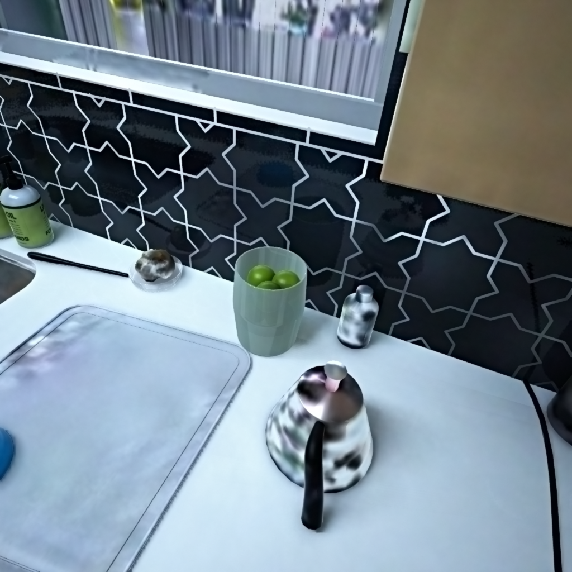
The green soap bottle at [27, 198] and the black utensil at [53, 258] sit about 5.0 inches from each other.
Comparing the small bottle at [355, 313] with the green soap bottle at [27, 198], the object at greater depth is the green soap bottle.
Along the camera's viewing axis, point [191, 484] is 20.4 inches out.
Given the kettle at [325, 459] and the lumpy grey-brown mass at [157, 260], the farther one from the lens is the lumpy grey-brown mass.
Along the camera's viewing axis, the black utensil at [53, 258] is 32.6 inches out.
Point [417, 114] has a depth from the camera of 8.5 inches.
